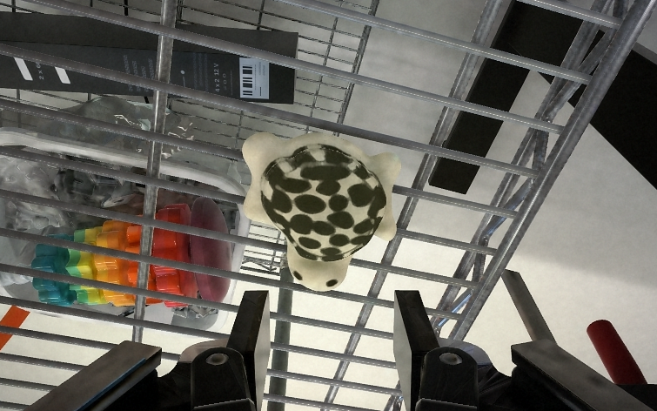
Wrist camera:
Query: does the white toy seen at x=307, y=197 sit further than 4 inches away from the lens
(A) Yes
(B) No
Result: A
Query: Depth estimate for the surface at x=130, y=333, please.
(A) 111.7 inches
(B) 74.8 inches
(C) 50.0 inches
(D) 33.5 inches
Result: C
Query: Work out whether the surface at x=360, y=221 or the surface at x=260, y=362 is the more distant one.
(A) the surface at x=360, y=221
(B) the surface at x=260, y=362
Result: A
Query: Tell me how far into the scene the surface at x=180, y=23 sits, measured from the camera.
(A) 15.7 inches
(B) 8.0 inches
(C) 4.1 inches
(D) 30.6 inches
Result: D
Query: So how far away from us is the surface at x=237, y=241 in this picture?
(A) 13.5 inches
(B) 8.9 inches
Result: B
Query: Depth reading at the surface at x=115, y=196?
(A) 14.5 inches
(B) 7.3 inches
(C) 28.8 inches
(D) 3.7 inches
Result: C
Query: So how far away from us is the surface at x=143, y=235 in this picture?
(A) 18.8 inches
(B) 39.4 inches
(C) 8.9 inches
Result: C
